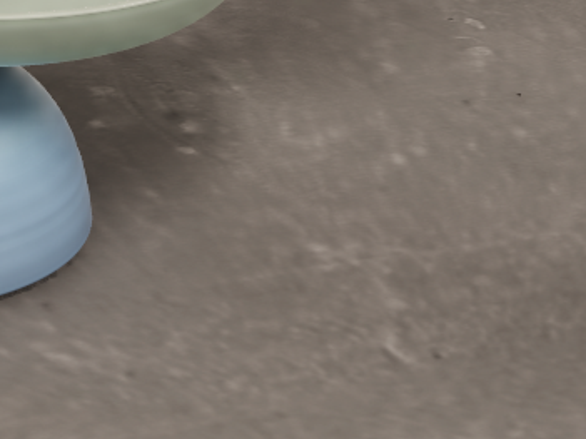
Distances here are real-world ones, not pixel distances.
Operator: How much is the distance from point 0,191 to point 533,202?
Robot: Approx. 0.211 m.
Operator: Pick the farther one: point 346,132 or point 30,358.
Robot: Point 346,132.
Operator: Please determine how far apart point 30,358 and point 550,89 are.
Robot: Approx. 0.307 m.
